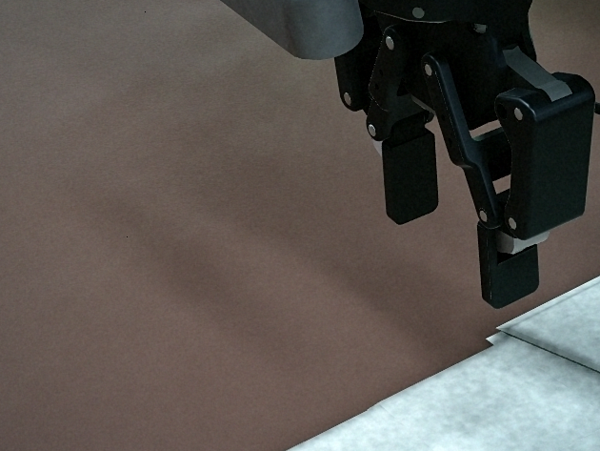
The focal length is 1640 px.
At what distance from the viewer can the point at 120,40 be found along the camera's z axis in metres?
1.017

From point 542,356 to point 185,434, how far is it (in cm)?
15.7

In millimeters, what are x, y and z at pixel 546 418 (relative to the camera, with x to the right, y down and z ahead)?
(101, 79, 671)

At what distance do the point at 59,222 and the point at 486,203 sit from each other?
31.3cm

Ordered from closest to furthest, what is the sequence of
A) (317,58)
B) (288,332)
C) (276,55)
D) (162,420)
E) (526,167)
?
(317,58)
(526,167)
(162,420)
(288,332)
(276,55)

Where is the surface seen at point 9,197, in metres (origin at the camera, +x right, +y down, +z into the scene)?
(-0.154, -0.015, 0.867)

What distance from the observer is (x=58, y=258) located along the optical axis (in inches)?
32.01

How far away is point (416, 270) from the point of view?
77.7 centimetres

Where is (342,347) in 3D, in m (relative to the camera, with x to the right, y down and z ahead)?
(0.019, 0.055, 0.732)

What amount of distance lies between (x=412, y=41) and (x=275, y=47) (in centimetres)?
38.9

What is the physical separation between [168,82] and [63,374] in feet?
0.909

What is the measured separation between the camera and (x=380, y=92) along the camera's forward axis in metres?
0.630

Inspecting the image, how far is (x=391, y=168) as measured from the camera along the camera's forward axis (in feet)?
2.171

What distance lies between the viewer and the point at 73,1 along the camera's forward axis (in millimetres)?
1074

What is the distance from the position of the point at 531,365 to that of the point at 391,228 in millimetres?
136

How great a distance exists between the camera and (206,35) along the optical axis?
101.3 centimetres

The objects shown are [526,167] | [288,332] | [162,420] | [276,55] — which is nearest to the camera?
[526,167]

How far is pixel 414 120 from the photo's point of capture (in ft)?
2.160

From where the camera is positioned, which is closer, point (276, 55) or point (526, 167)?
point (526, 167)

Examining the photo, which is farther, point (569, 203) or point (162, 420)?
point (162, 420)

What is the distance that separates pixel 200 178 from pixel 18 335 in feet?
0.499

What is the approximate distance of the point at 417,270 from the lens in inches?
30.60
